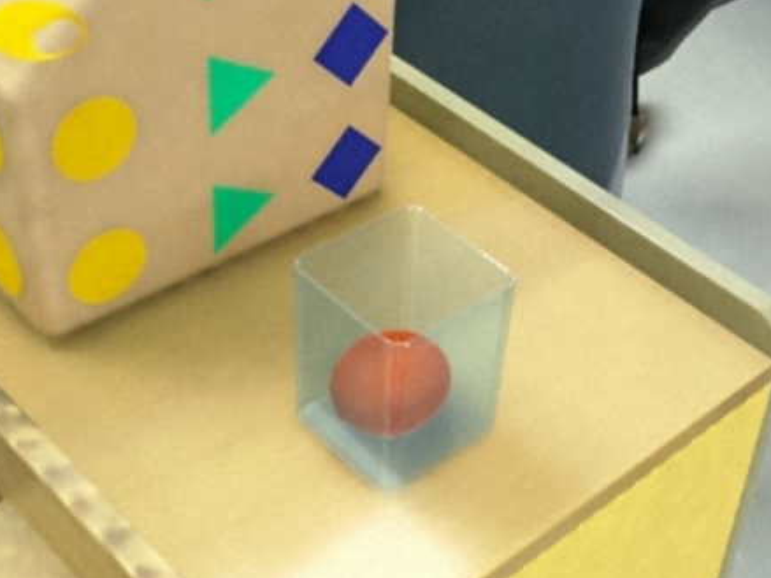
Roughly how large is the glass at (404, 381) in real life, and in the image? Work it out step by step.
Real size ≈ 10.5 cm
Endpoints: (404, 205), (404, 490)
Size in the image = 490 - 205 = 285 px
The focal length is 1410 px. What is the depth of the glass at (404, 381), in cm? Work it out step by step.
Depth = focal length · real size / size in the image = 1410 · 10.5 / 285 = 51.9 cm
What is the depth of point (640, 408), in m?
0.57
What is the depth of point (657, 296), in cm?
62.5
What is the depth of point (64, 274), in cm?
54.6
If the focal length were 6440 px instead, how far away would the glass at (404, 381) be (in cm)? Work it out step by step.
Depth = focal length · real size / size in the image = 6440 · 10.5 / 285 = 237.3 cm
